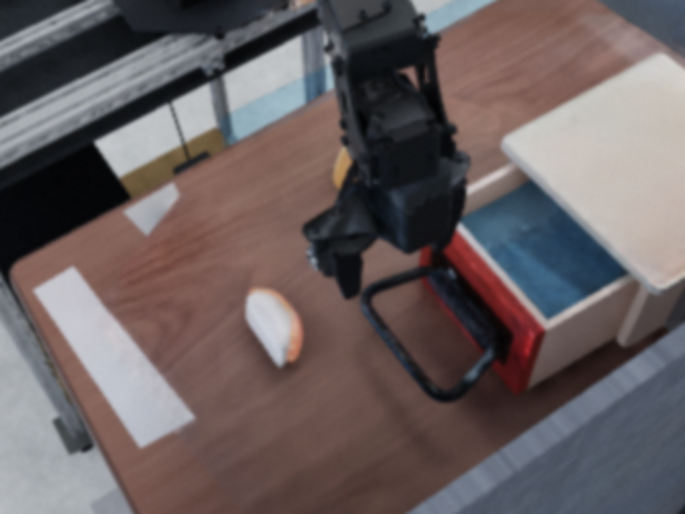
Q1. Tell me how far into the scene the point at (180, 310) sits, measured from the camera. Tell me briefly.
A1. About 685mm.

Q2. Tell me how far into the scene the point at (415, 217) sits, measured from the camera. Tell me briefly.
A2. About 458mm.

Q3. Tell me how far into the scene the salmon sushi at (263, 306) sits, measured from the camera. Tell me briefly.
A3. About 650mm.

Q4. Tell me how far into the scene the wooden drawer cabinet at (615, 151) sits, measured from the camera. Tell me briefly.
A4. About 636mm.

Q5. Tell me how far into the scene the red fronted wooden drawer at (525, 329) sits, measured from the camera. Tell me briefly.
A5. About 585mm.

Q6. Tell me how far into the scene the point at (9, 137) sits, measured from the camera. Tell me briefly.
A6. About 764mm.

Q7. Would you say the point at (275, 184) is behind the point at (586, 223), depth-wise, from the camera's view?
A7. Yes

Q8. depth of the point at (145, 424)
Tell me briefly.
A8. Roughly 638mm from the viewpoint.

